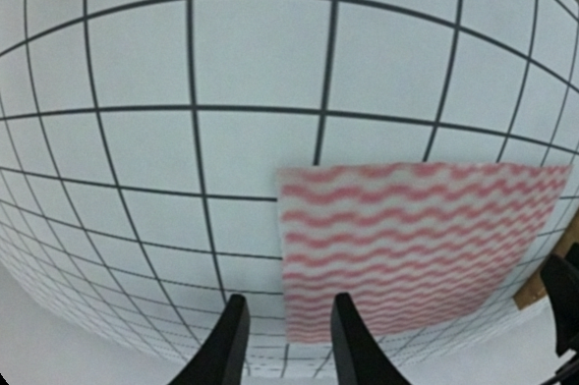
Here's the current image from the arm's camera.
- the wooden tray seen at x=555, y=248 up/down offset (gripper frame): down 4 centimetres
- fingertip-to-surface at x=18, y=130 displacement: left 16 centimetres, up 9 centimetres and forward 2 centimetres
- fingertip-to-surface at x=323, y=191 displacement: right 1 centimetre, up 5 centimetres and forward 2 centimetres
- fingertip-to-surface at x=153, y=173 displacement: left 6 centimetres, up 6 centimetres and forward 2 centimetres
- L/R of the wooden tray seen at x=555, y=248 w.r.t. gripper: right
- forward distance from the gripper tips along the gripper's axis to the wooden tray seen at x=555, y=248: 3 centimetres
